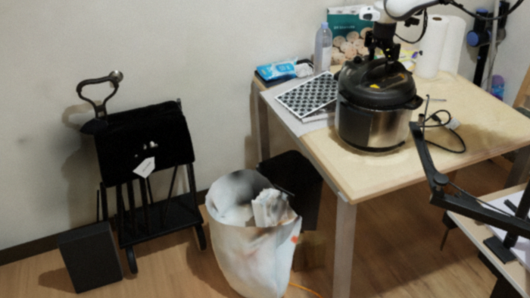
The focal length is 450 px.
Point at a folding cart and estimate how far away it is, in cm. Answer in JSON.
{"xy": [120, 142], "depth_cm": 184.5}
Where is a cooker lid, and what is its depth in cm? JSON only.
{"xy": [391, 88], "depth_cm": 153.7}
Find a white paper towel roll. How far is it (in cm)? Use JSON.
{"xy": [434, 48], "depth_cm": 201.7}
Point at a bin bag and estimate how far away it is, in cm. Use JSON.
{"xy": [253, 260], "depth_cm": 183.5}
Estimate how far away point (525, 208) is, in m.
1.149
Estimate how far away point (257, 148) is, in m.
2.462
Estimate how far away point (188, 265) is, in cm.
217.6
